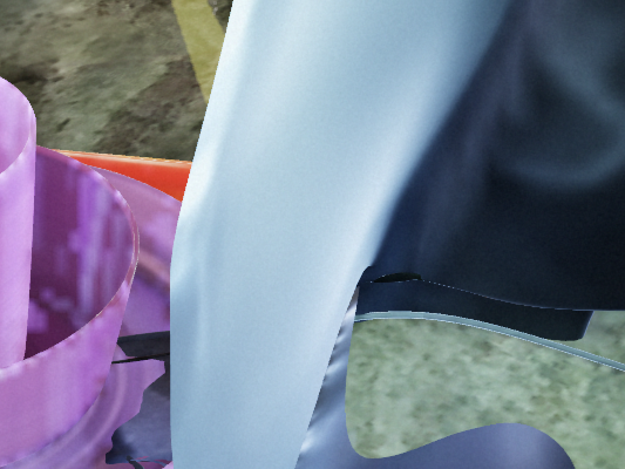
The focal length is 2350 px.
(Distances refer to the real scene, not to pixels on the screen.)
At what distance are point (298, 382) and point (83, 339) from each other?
6.0cm

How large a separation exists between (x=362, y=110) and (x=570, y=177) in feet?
0.28

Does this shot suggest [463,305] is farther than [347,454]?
Yes

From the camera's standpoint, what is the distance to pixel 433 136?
0.68 m

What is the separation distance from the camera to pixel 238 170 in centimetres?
54.0

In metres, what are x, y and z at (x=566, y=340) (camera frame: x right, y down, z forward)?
(0.077, 0.032, 0.714)

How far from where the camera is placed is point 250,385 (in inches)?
23.26

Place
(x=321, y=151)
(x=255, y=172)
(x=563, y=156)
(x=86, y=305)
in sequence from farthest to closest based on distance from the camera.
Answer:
(x=86, y=305)
(x=563, y=156)
(x=321, y=151)
(x=255, y=172)

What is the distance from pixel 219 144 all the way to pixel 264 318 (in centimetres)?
8.3

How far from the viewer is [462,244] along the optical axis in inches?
27.28

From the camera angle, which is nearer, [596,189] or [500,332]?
[596,189]

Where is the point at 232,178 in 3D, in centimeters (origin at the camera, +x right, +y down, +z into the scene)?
(-1.8, -1.3, 53.9)

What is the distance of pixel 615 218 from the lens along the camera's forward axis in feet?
2.20

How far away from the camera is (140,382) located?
696 millimetres

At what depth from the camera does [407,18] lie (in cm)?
59.2

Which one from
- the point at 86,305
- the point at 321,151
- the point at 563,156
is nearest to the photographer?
the point at 321,151

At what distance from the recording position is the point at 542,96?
2.091ft

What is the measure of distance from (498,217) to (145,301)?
0.391 feet

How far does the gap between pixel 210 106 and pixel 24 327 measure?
205 mm

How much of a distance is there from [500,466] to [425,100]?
5.14 inches

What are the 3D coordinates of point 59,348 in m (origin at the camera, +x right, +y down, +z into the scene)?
(-0.068, 0.031, 0.634)

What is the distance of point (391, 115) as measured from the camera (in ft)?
2.04

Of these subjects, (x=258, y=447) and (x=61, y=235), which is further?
(x=61, y=235)
